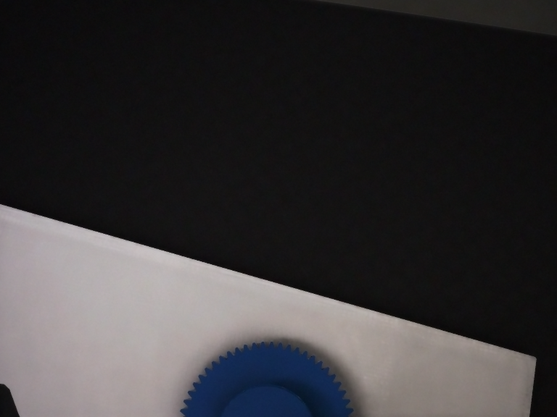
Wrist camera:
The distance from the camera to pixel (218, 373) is 17.7 centimetres.
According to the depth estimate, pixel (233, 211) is 21.3 centimetres from the camera.
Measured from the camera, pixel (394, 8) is 114.6 centimetres away.
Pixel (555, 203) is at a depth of 21.5 centimetres.
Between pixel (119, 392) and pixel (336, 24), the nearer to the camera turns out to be pixel (119, 392).
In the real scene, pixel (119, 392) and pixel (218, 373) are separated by 4.0 centimetres, point to point.
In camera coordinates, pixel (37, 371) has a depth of 18.7 centimetres.
